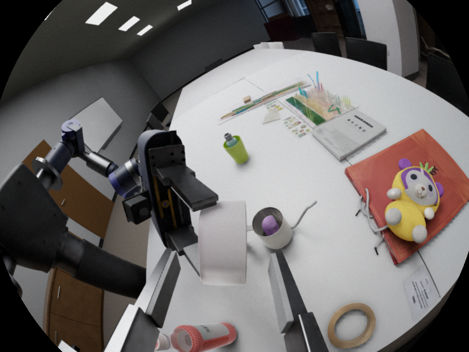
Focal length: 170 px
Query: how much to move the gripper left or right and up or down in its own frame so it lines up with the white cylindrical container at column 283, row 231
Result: To center the white cylindrical container at column 283, row 231 on the tool axis, the gripper moves 11.4 cm to the right and 13.3 cm down.
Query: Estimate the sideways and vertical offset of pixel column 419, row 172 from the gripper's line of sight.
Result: The in-plane displacement between the gripper axis and pixel column 419, row 172 amounts to 40.1 cm to the right and 3.1 cm up.
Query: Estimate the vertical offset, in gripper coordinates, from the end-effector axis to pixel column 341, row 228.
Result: The up/down offset of pixel column 341, row 228 from the tool axis, in the gripper frame, is 13.5 cm down.
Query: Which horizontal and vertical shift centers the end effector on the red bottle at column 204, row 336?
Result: The gripper is lined up with the red bottle at column 204, row 336 once it moves 4.5 cm to the left and 24.9 cm down.
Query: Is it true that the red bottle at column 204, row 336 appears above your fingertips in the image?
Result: No.
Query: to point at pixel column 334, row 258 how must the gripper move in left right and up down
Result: Lining the jaws up with pixel column 334, row 258 requires a translation of 23.0 cm to the right and 18.2 cm down.
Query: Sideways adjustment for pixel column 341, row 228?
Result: The TCP must translate sideways to align with pixel column 341, row 228, by 26.1 cm to the right.
